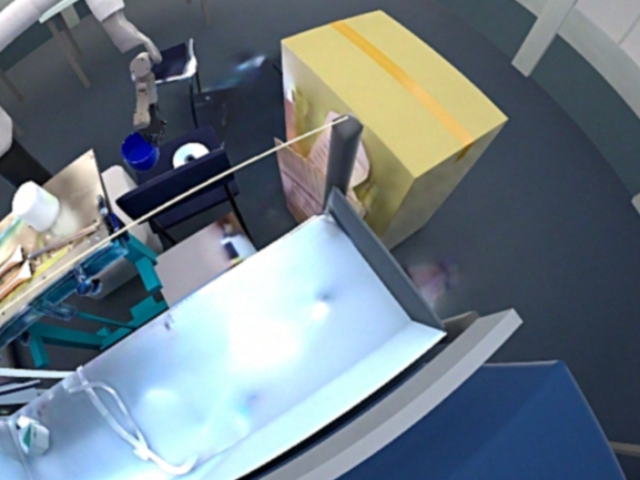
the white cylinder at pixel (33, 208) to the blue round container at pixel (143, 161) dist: 0.4 m.
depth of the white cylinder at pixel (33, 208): 0.6 m.
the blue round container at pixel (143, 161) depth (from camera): 0.9 m.
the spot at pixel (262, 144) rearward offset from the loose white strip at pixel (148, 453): 1.1 m.
